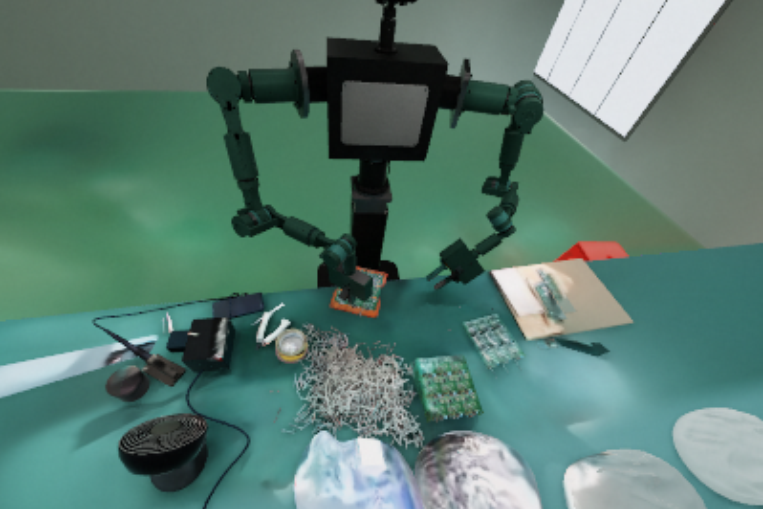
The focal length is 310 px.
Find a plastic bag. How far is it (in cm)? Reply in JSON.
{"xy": [335, 492], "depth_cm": 78.2}
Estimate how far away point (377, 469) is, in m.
0.83
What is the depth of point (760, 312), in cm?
131.7
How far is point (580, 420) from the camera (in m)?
0.97
